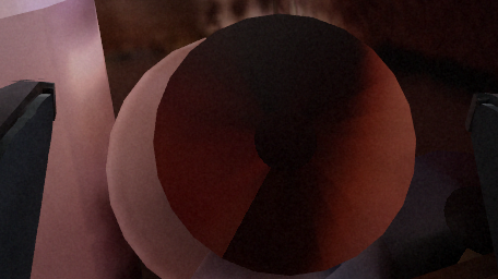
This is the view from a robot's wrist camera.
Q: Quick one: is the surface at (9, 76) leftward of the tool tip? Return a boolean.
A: true
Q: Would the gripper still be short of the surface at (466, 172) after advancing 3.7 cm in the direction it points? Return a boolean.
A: false
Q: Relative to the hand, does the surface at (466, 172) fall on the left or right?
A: The lateral correction needed for the surface at (466, 172) is to the right.
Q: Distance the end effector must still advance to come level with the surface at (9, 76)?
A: The forward offset of the surface at (9, 76) from the gripper's fingertips along the approach axis is 5.4 cm.
